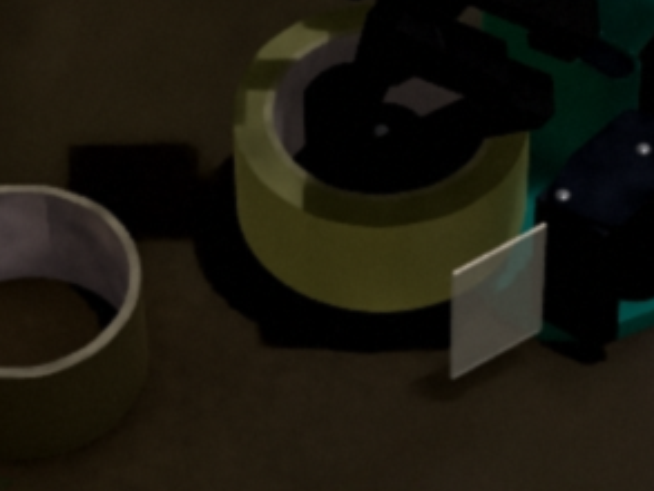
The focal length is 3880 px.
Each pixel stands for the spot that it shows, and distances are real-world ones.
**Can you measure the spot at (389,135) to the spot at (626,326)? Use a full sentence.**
Measured point to point, the spot at (389,135) and the spot at (626,326) are 0.4ft apart.

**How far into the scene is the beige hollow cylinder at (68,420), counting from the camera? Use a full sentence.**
The z-distance from the camera to the beige hollow cylinder at (68,420) is 4.3ft.

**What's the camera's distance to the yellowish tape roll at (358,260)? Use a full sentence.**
From the viewpoint of this photo, the yellowish tape roll at (358,260) is 4.3ft away.

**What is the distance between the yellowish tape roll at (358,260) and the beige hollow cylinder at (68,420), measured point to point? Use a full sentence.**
The segment joining the yellowish tape roll at (358,260) and the beige hollow cylinder at (68,420) has a length of 0.4ft.

